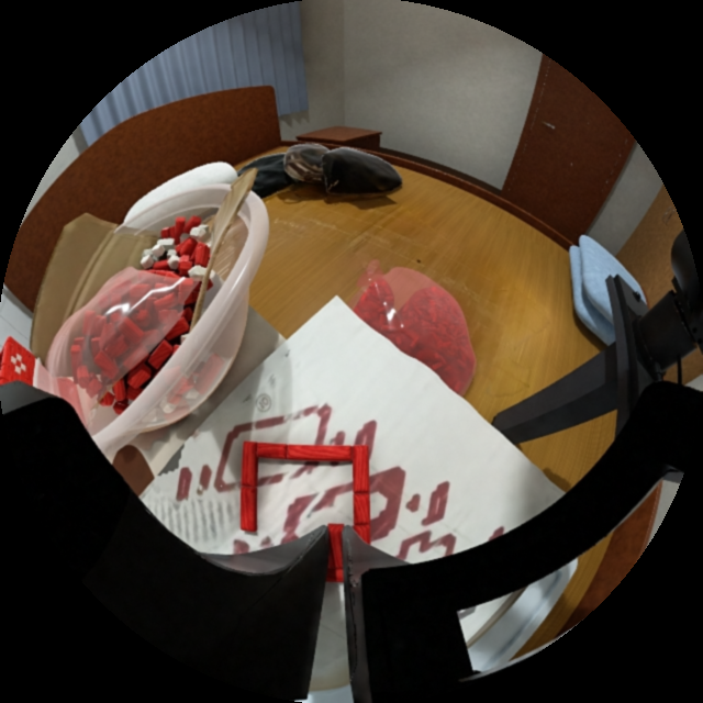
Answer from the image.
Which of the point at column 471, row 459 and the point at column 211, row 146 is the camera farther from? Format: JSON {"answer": "point at column 211, row 146"}
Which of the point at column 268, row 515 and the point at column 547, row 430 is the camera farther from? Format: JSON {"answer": "point at column 547, row 430"}
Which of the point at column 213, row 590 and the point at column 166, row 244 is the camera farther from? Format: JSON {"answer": "point at column 166, row 244"}
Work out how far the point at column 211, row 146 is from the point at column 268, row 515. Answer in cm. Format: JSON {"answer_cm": 178.1}
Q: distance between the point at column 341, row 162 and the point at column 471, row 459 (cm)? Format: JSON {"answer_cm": 100.9}
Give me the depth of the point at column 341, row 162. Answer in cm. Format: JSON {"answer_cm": 73.9}
